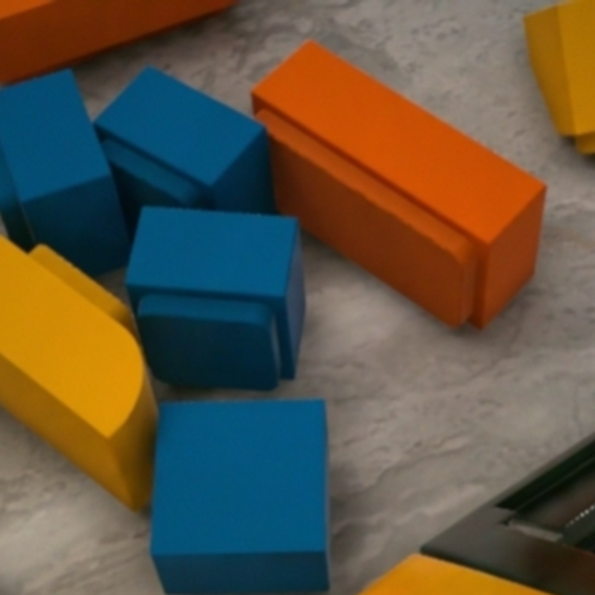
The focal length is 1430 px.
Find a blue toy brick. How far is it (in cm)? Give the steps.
Pixel: (221, 507)
Edges: (237, 401), (242, 593)
Size in the image = √((242 - 237)² + (593 - 401)²) = 192 px
True size ≈ 3.6 cm
Distance from the camera = focal length × true size / size in the image = 1430 × 3.6 / 192 = 26.8 cm
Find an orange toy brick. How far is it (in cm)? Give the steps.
Pixel: (456, 188)
Edges: (250, 90), (530, 277)
Size in the image = √((530 - 250)² + (277 - 90)²) = 337 px
True size ≈ 7.1 cm
Distance from the camera = focal length × true size / size in the image = 1430 × 7.1 / 337 = 30.1 cm
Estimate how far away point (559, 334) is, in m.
0.307
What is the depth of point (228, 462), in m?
0.265
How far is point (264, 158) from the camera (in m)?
0.303
